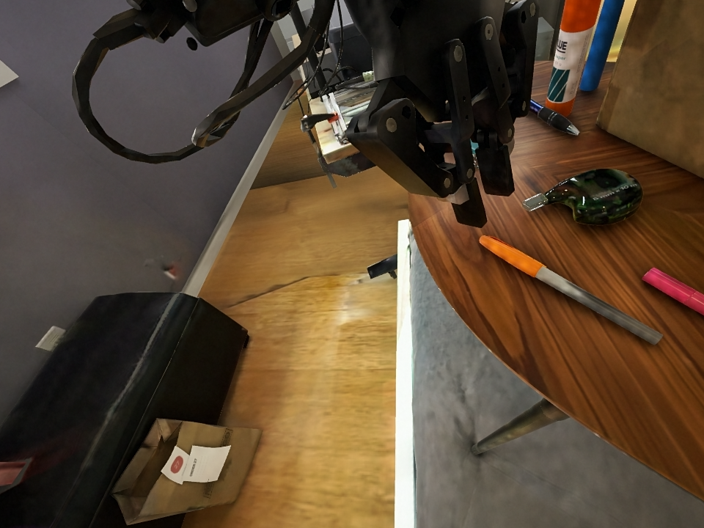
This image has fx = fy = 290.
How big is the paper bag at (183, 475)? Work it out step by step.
Real size ≈ 37.5 cm
Edges: (125, 469), (243, 482)
Apparent size = √((243 - 125)² + (482 - 469)²) = 119 px
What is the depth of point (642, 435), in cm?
15.0
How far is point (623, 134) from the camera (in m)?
0.266
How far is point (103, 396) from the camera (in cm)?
85.9
